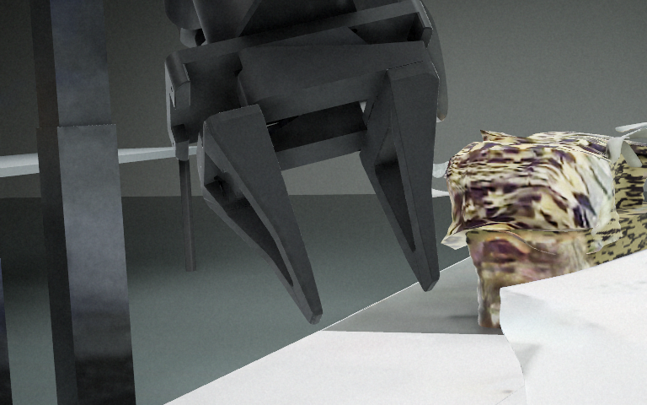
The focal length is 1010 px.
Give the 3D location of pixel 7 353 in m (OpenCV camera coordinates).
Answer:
(-0.235, 0.113, 0.755)

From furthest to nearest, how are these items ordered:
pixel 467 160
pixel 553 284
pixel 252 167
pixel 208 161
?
pixel 467 160
pixel 553 284
pixel 208 161
pixel 252 167

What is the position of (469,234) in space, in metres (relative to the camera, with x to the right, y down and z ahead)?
(0.119, 0.026, 0.829)

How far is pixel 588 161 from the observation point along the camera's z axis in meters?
0.78

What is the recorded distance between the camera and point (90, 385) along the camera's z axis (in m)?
0.79

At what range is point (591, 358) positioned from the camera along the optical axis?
1.024 feet

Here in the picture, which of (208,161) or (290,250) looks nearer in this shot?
(290,250)

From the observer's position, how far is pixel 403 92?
1.217 feet

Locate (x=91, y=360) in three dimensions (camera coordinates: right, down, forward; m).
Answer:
(-0.180, 0.122, 0.785)

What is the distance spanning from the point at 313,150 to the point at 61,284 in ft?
1.44

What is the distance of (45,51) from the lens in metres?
0.78

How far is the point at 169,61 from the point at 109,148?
0.43 meters

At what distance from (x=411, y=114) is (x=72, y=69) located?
46.0cm

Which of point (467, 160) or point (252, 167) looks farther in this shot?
point (467, 160)

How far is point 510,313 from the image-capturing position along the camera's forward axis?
376mm

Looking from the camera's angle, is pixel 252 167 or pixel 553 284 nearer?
pixel 252 167

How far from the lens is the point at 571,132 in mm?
967

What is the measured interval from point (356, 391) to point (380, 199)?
29.0 cm

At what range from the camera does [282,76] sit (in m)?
0.37

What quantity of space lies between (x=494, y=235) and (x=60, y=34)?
0.37m

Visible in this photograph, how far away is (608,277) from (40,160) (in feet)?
1.76

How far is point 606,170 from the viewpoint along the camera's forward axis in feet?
2.59

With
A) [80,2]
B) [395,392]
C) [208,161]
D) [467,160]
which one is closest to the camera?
[208,161]
